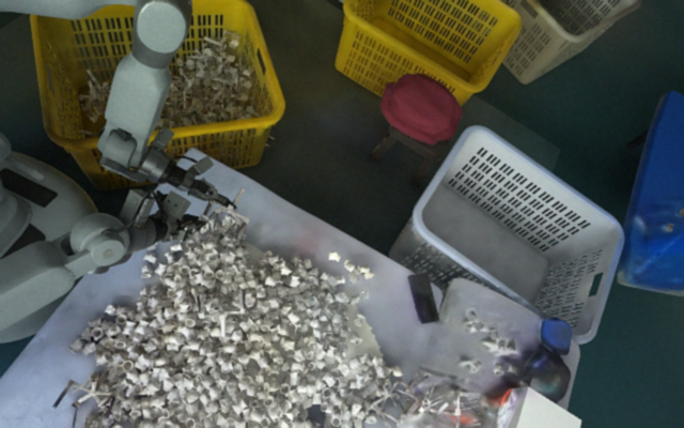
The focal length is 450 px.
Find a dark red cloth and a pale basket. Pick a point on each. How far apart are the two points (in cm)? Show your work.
Dark red cloth: pixel (439, 109), depth ≈ 181.9 cm
Pale basket: pixel (441, 223), depth ≈ 202.3 cm
Gap in the image plane ≈ 46.3 cm
Depth gap = 202.3 - 181.9 = 20.4 cm
Total distance = sqrt(gap in the image plane^2 + depth gap^2) = sqrt(46.3^2 + 20.4^2) = 50.6 cm
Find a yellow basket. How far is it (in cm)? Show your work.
Position in the image: (370, 61)
Edges: (336, 53), (506, 53)
Span in pixels = 506 - 336 = 170 px
Real span ≈ 75.7 cm
Depth = focal length * real span / span in pixels = 450 * 75.7 / 170 = 200.4 cm
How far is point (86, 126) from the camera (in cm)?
178.5
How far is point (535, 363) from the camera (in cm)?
136.4
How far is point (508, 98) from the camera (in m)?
2.461
